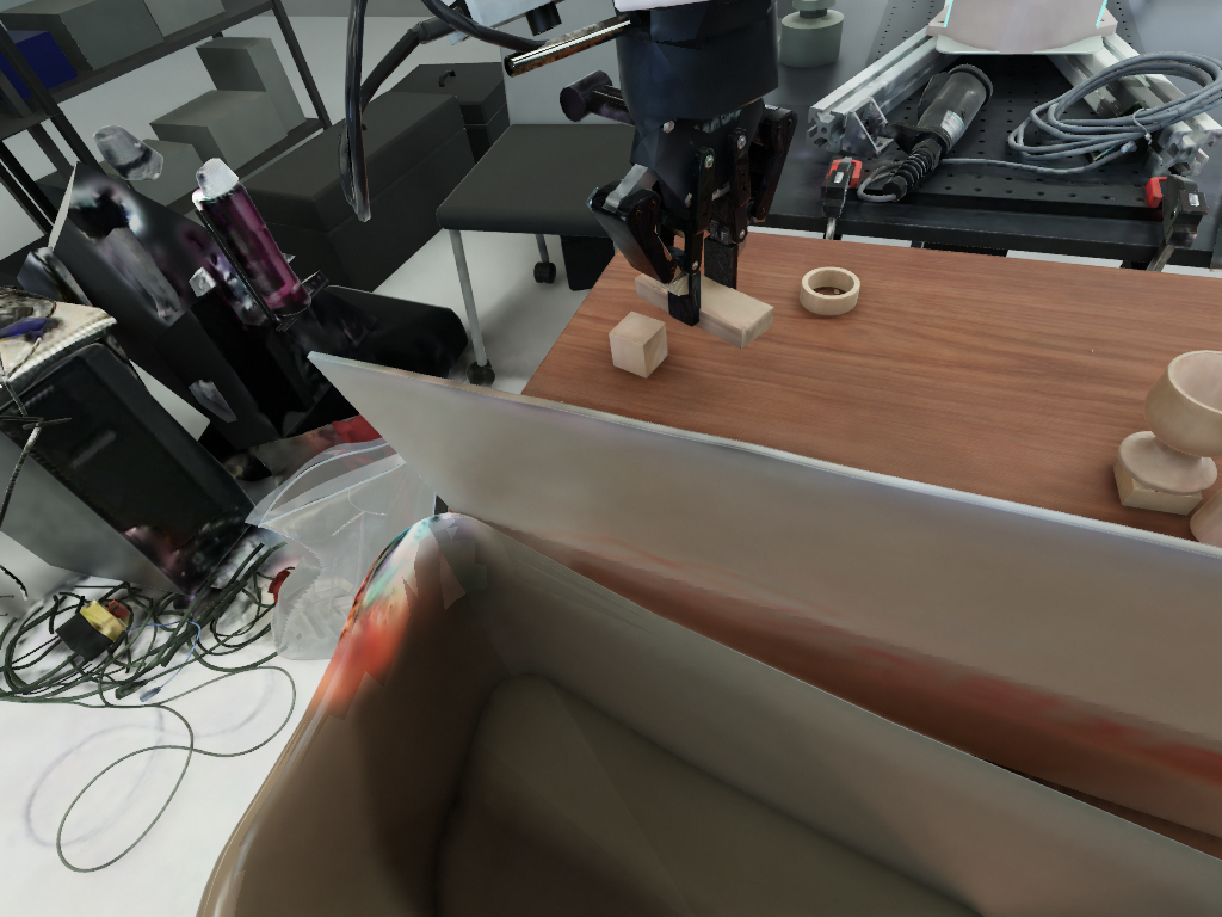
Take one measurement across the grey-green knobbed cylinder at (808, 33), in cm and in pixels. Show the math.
True span ~ 8.0 cm
Opposite edges: (780, 33), (842, 33)
Apparent span = 842 - 780 = 62 px
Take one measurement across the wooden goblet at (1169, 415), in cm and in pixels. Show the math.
True span ~ 6.7 cm
Opposite edges: (1169, 362), (1169, 494)
Apparent span = 494 - 362 = 132 px
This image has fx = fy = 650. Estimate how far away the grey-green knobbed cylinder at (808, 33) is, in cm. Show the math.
Distance from the camera = focal length * true span / apparent span = 650 * 8.0 / 62 = 83.9 cm
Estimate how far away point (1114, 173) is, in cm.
59.0
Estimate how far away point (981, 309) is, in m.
0.46
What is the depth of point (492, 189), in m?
1.34
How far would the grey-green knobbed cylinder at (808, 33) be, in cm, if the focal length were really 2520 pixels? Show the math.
Distance from the camera = focal length * true span / apparent span = 2520 * 8.0 / 62 = 325.2 cm
